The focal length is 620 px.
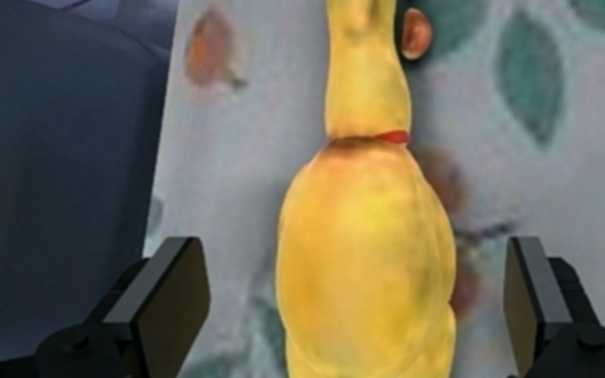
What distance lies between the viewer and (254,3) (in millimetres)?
188

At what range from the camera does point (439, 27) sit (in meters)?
0.179

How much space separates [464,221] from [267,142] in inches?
2.46

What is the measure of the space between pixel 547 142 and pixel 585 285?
0.044m

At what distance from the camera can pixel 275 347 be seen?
0.190 meters

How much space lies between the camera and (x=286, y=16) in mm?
187

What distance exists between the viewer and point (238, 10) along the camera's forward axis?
0.189 m

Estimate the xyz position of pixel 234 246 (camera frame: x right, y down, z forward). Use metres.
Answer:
(-0.019, 0.017, 0.191)

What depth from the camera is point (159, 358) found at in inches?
5.18

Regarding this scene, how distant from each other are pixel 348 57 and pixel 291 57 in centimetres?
2.8

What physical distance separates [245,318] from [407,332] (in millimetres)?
59

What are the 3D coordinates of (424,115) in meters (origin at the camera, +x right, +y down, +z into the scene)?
(0.036, -0.022, 0.180)

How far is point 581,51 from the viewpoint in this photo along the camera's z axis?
171 millimetres

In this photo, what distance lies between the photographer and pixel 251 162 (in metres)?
0.190
